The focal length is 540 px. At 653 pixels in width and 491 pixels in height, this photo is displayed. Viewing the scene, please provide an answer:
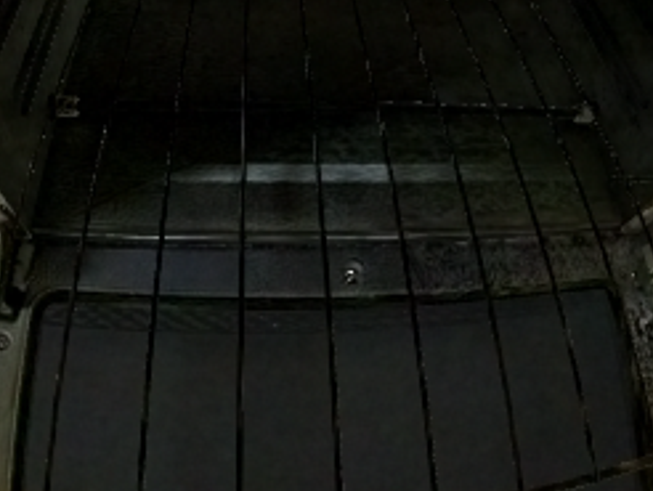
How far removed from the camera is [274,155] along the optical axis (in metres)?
0.28

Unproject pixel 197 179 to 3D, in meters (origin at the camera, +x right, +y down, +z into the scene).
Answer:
(-0.064, -0.033, 0.263)

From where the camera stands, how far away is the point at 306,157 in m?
0.28

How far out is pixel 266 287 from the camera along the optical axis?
0.811ft

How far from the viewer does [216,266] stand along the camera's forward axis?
24.8 cm

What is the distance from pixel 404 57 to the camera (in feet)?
1.06

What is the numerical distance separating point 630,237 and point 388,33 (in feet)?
0.65

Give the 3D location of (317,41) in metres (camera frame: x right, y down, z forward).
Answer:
(-0.004, -0.127, 0.319)

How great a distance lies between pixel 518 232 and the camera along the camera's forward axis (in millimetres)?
276

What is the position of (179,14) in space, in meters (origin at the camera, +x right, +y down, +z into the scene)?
(-0.095, -0.149, 0.316)

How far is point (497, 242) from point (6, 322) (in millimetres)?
244

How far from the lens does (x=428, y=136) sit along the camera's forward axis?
0.30 metres

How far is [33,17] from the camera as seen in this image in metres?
0.22

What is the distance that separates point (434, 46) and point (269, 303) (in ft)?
0.66

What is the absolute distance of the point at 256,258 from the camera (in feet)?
0.83
